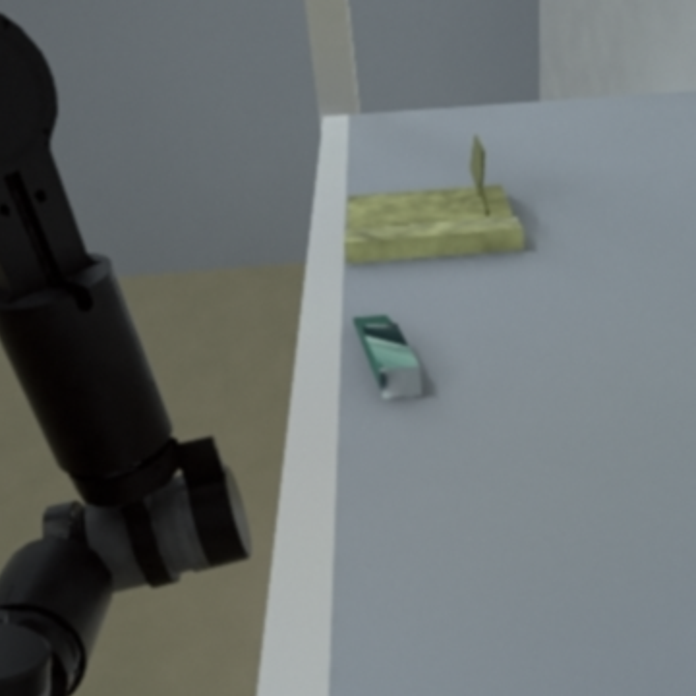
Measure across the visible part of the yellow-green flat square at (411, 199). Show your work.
Real size ≈ 11.9 cm
Edges: (348, 204), (504, 192)
Size in pixels = √((504 - 348)² + (204 - 192)²) = 156 px
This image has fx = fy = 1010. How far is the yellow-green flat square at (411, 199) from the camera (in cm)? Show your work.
Distance = focal length × real size / size in pixels = 1010 × 11.9 / 156 = 77.0 cm
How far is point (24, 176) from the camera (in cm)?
59.6
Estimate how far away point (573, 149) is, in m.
0.874
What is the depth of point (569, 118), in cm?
95.7
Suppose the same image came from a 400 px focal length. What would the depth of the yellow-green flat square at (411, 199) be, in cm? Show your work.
Distance = focal length × real size / size in pixels = 400 × 11.9 / 156 = 30.5 cm
